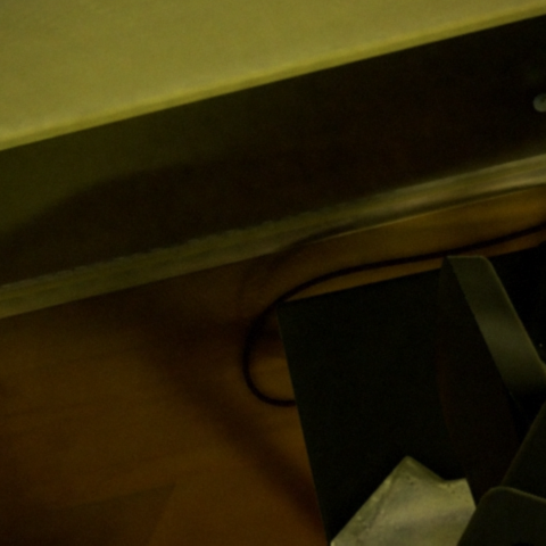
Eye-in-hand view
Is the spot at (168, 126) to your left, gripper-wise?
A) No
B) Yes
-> B) Yes
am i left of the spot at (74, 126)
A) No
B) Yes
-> A) No
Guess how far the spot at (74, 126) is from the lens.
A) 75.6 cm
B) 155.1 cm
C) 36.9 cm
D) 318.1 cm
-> C) 36.9 cm
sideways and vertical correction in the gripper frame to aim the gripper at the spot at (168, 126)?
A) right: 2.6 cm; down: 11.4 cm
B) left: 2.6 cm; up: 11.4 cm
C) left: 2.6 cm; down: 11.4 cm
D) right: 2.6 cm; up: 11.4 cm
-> C) left: 2.6 cm; down: 11.4 cm
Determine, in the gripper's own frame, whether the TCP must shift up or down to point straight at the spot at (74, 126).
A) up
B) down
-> B) down
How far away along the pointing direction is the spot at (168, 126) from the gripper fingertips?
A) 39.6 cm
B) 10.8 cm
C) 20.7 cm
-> A) 39.6 cm
